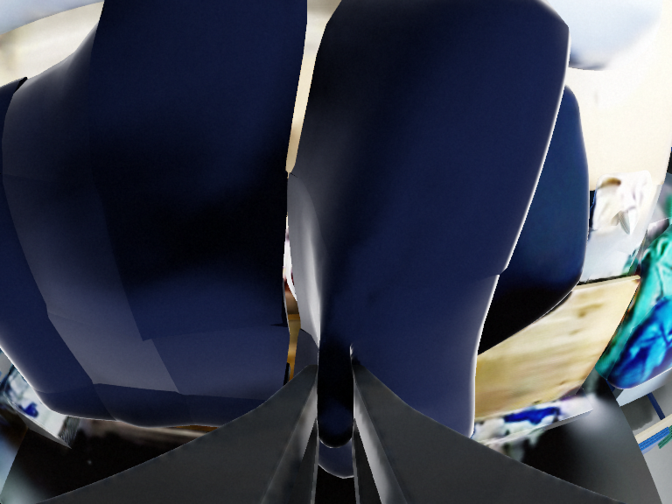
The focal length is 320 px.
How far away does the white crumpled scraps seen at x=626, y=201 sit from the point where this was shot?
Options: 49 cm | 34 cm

34 cm

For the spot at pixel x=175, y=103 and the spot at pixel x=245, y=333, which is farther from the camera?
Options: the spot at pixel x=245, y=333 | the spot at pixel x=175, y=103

the spot at pixel x=245, y=333

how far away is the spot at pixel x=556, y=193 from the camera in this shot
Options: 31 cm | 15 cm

31 cm

